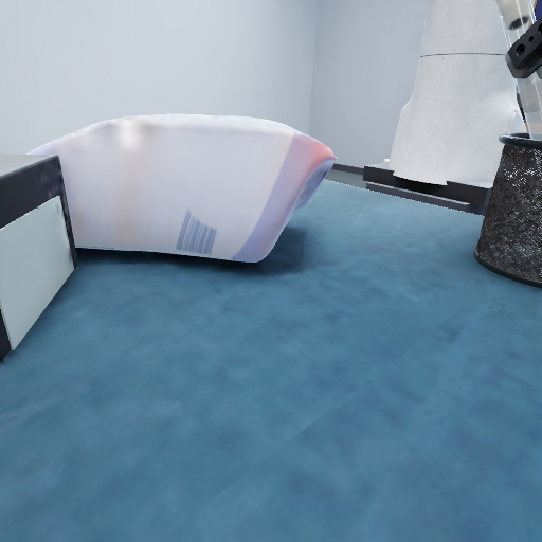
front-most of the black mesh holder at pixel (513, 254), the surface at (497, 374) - the surface at (497, 374)
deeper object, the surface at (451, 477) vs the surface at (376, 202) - the surface at (376, 202)
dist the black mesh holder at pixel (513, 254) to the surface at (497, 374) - 116 mm
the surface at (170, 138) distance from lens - 217 mm
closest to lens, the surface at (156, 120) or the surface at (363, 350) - the surface at (363, 350)
